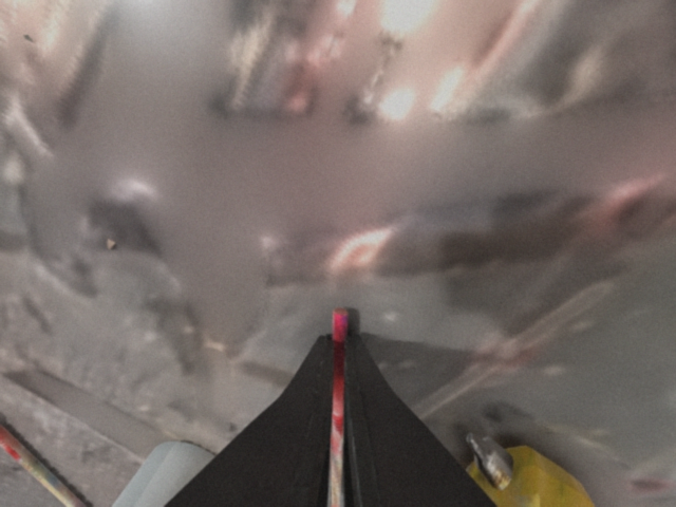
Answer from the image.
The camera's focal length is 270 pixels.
camera-nearest of point (667, 275) and the thin stick located at (5, 440) = Point (667, 275)
point (469, 482) / point (667, 275) distance = 93 millimeters
dist point (419, 278) to the thin stick located at (5, 440) = 207 millimeters
point (419, 278) camera distance = 87 millimeters
real distance point (567, 245) to point (284, 336) = 94 millimeters
measured depth of point (469, 482) = 38 millimeters
